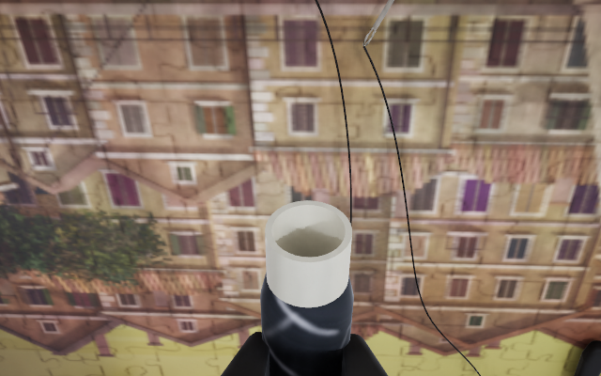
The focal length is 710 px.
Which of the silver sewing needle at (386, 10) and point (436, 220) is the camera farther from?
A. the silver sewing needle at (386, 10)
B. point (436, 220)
B

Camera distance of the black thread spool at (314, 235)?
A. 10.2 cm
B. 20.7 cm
A

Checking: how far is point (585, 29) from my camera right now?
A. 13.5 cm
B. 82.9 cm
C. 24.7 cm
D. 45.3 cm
A

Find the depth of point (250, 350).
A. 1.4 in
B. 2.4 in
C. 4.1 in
C

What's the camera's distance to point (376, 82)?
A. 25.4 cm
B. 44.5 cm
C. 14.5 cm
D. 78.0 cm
C

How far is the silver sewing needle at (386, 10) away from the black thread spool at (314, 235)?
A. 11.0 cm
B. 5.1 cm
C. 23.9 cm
B

